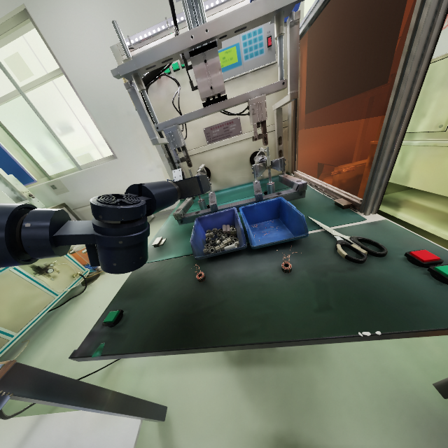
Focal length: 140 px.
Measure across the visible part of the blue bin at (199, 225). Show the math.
Actual span ~ 12.3 cm
Opposite edges: (190, 240), (242, 227)
Span in the image = sqrt((242 - 190)**2 + (240 - 227)**2) = 54 px
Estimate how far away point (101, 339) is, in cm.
23.4
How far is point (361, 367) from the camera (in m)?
0.582
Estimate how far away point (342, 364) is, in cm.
60.2
